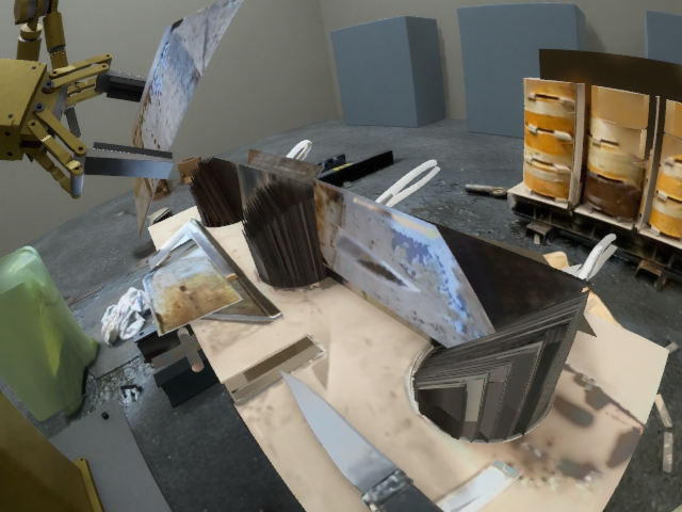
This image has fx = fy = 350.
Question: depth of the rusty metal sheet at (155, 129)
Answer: About 26.3 cm.

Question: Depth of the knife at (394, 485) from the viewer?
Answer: Around 13.9 cm.

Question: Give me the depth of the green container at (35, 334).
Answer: The camera is 57.2 cm from the green container at (35, 334).

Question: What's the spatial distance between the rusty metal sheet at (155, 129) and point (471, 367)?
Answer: Estimated: 29.9 cm.

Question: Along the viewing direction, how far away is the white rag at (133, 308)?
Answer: 92.1 cm from the camera.

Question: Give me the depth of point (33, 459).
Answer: Its depth is about 32.3 cm.

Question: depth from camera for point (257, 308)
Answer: Somewhere near 28.6 cm.

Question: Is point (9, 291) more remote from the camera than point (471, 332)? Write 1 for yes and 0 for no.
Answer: 1

